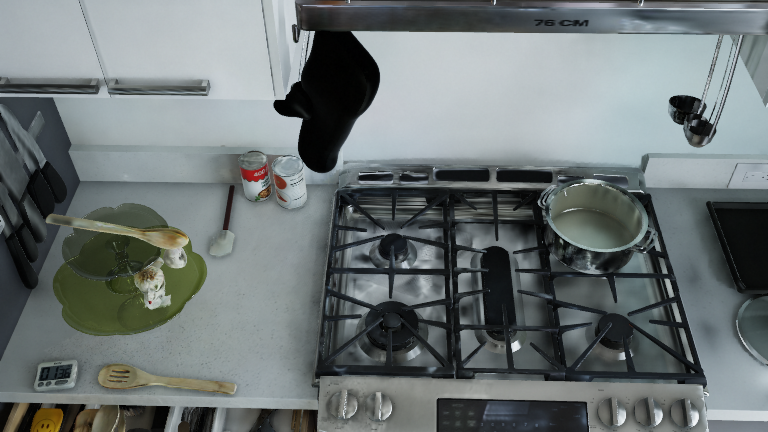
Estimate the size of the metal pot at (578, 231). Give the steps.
Actual size: about 22.6 cm
Edge pixels: (544, 236), (646, 215)
Apparent size = sqrt((646 - 544)^2 + (236 - 215)^2) = 104 px
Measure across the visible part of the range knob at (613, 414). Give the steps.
Actual size: about 5.5 cm
Edge pixels: (601, 402), (622, 423)
Apparent size = sqrt((622 - 601)^2 + (423 - 402)^2) = 30 px
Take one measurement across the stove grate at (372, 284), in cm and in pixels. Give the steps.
Actual size: about 27.6 cm
Edge pixels: (325, 284), (449, 284)
Apparent size = 449 - 325 = 124 px
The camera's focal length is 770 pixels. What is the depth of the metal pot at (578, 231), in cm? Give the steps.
Distance from the camera = focal length * actual size / apparent size = 770 * 22.6 / 104 = 167.3 cm
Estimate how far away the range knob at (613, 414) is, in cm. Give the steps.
Distance from the camera = focal length * actual size / apparent size = 770 * 5.5 / 30 = 141.2 cm
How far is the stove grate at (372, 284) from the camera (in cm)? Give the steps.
Distance from the camera = focal length * actual size / apparent size = 770 * 27.6 / 124 = 171.4 cm
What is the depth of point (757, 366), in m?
1.575
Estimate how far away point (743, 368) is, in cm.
157.2
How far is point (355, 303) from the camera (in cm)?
164.6
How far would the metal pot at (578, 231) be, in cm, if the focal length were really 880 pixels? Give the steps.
Distance from the camera = focal length * actual size / apparent size = 880 * 22.6 / 104 = 191.2 cm
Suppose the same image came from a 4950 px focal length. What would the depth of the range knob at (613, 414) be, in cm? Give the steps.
Distance from the camera = focal length * actual size / apparent size = 4950 * 5.5 / 30 = 907.5 cm
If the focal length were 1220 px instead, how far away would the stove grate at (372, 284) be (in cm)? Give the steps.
Distance from the camera = focal length * actual size / apparent size = 1220 * 27.6 / 124 = 271.5 cm
